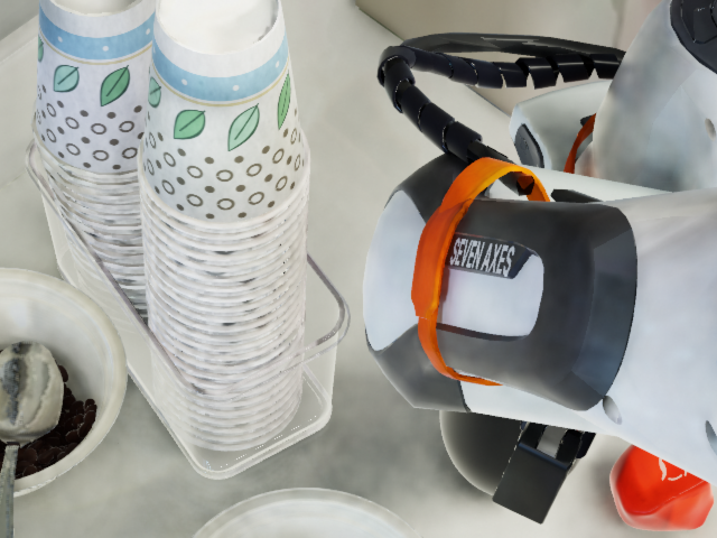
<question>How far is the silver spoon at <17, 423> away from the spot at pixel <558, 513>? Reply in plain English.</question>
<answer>The straight-line distance between the silver spoon at <17, 423> and the spot at pixel <558, 513> is 0.32 metres.</answer>
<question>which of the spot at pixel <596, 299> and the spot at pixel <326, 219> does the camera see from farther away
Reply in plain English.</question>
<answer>Between the spot at pixel <596, 299> and the spot at pixel <326, 219>, the more distant from the lens is the spot at pixel <326, 219>.</answer>
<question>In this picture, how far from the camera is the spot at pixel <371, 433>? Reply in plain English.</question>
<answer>From the viewpoint of this photo, the spot at pixel <371, 433> is 1.27 metres away.</answer>
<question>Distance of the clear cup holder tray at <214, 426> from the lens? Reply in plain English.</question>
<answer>From where the picture was taken, the clear cup holder tray at <214, 426> is about 1.20 metres away.</answer>
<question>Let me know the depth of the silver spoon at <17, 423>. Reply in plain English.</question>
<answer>The distance from the camera to the silver spoon at <17, 423> is 1.25 metres.</answer>
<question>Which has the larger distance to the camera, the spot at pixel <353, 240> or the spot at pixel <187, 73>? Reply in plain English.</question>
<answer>Of the pair the spot at pixel <353, 240> and the spot at pixel <187, 73>, the one farther out is the spot at pixel <353, 240>.</answer>
